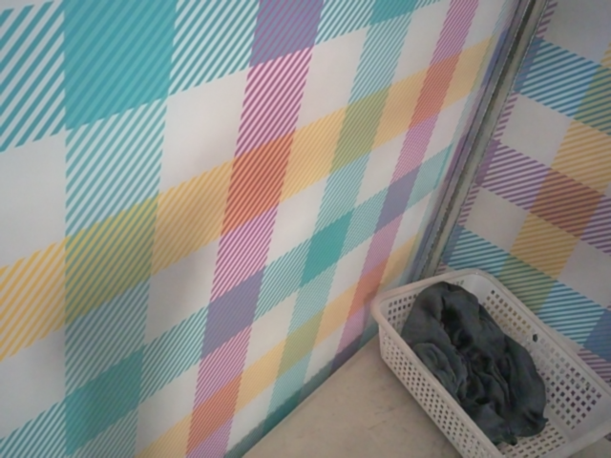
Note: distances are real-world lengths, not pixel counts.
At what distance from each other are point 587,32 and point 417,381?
0.559m

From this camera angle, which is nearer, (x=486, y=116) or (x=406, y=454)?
(x=406, y=454)

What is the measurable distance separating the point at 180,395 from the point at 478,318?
1.819ft

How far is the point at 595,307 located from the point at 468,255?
8.93 inches

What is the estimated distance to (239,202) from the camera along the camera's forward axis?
2.225 feet

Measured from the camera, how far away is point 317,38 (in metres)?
0.638

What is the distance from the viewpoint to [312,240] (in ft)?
2.841

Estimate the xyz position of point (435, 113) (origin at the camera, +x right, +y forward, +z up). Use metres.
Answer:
(0.177, 0.980, 0.157)

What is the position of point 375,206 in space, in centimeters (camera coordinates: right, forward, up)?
(9.5, 98.0, 3.0)

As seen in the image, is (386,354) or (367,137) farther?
(386,354)

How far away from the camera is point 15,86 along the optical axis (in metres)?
0.408

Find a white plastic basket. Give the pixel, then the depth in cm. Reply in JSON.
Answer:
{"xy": [472, 277], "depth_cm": 125.8}

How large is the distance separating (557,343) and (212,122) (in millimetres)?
794

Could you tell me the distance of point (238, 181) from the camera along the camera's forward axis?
657mm

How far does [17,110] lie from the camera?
41.8cm

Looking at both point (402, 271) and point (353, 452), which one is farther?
point (402, 271)

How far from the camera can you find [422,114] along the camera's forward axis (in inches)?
37.12

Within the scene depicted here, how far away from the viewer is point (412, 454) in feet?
3.461
